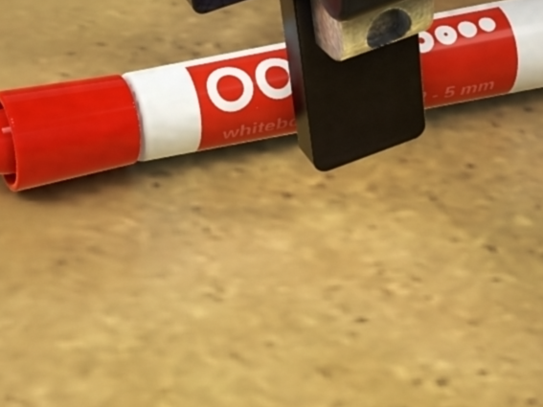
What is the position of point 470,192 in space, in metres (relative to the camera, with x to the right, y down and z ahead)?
(0.036, -0.002, 0.359)

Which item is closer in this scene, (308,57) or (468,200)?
(308,57)

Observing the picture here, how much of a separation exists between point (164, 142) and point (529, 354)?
77 mm

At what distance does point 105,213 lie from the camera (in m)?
0.348

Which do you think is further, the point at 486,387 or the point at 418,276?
the point at 418,276

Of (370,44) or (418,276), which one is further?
(418,276)

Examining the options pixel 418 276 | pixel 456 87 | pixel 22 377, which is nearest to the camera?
pixel 22 377

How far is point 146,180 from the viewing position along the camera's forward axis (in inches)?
14.06

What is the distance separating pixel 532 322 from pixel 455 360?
0.017 metres

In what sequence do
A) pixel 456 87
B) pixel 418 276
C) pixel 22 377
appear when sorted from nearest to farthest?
pixel 22 377, pixel 418 276, pixel 456 87

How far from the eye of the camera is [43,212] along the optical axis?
34.8 centimetres

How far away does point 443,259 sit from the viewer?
1.121 ft

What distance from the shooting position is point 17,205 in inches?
13.74

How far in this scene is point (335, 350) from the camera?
12.59 inches

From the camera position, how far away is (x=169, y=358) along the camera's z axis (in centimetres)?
31.6

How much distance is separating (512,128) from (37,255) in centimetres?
9.7

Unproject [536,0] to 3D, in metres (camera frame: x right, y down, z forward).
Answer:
(0.051, -0.039, 0.380)

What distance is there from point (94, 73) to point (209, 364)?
0.299 feet

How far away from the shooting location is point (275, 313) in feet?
1.073

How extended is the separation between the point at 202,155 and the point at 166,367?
61 mm

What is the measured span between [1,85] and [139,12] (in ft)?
0.129

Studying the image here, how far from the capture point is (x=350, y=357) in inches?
12.55

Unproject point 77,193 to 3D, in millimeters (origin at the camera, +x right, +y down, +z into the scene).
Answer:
(-35, -2, 353)
